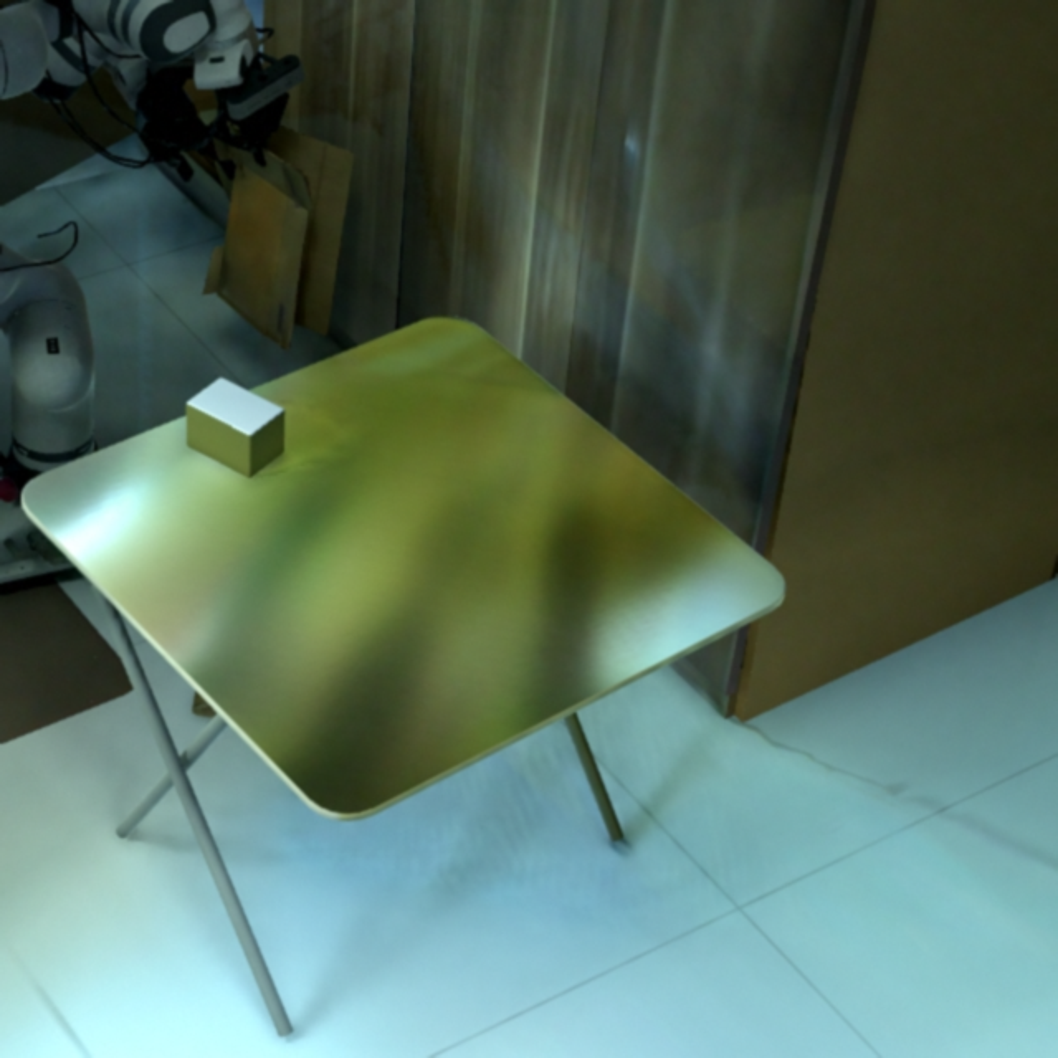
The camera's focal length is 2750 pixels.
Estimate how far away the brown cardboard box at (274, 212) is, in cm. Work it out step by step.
Actual size ~ 29.8 cm
Opposite edges: (257, 330), (287, 127)
Apparent size = sqrt((287 - 257)**2 + (330 - 127)**2) = 205 px
Distance = focal length * actual size / apparent size = 2750 * 29.8 / 205 = 399.8 cm
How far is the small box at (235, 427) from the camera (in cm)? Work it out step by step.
Actual size ~ 13.2 cm
Opposite edges: (186, 402), (283, 452)
Apparent size = sqrt((283 - 186)**2 + (452 - 402)**2) = 109 px
Distance = focal length * actual size / apparent size = 2750 * 13.2 / 109 = 333.0 cm
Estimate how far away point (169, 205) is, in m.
4.57
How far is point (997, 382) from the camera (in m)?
3.61
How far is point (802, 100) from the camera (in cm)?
313.8
